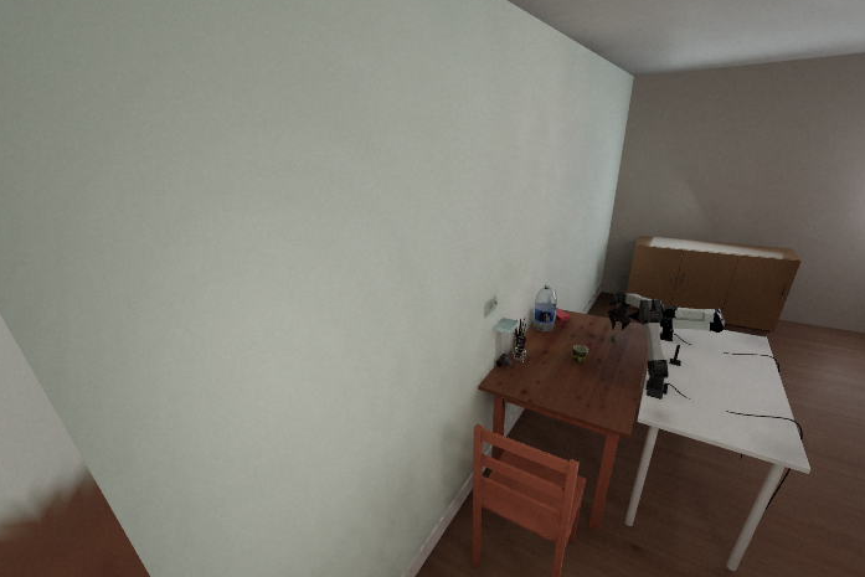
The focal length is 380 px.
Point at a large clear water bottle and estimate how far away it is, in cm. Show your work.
Position in the image: (547, 304)
Edge pixels: (543, 331), (547, 288)
Size in pixels = √((547 - 543)² + (331 - 288)²) = 43 px
Real size ≈ 30.1 cm
Depth = focal length × real size / size in pixels = 380 × 30.1 / 43 = 266.0 cm
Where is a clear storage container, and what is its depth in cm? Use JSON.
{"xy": [506, 362], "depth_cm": 217.8}
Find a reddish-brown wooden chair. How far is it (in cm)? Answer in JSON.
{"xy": [526, 477], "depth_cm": 151.1}
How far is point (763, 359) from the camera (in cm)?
217.1
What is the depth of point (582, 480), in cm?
184.7
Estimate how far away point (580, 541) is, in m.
2.019
